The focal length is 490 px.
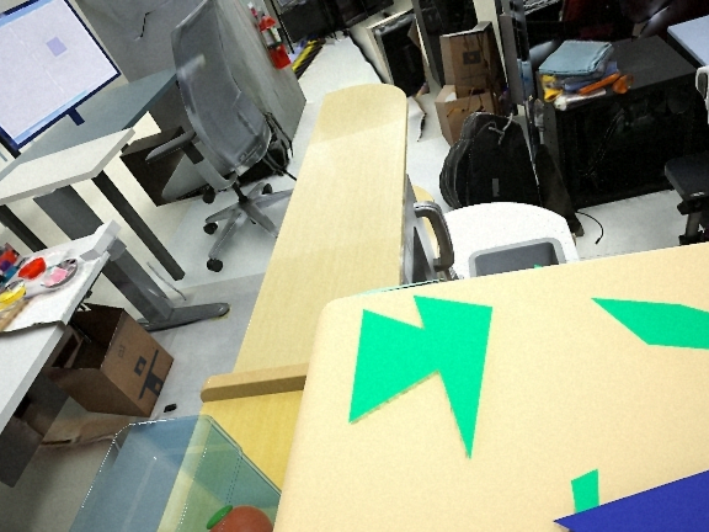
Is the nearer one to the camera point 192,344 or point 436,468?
point 436,468

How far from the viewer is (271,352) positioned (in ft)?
1.44

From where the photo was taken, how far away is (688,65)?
1.50 metres

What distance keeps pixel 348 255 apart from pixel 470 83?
78.43 inches

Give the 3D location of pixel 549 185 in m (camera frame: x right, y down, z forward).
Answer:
(0.681, -0.282, 1.694)

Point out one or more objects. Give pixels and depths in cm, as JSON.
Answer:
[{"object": "desk chair", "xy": [200, 80], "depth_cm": 190.0}, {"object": "folded cloths", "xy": [568, 86], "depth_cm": 156.2}]

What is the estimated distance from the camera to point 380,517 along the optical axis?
0.10 m

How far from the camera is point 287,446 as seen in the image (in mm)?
336

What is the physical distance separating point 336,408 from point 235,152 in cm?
206.6

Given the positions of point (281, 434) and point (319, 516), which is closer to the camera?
point (319, 516)

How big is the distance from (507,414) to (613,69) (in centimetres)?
175.8

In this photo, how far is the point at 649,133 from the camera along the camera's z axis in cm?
168.3

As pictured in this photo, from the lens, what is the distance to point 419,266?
23.87 inches

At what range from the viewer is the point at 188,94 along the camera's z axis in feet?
6.04

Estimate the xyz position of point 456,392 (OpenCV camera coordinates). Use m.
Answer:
(0.024, 0.030, 0.114)

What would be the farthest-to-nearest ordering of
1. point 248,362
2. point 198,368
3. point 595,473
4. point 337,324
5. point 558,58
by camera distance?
point 198,368 → point 558,58 → point 248,362 → point 337,324 → point 595,473

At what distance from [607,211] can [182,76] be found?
1.65 meters

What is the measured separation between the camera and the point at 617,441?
9.6 cm
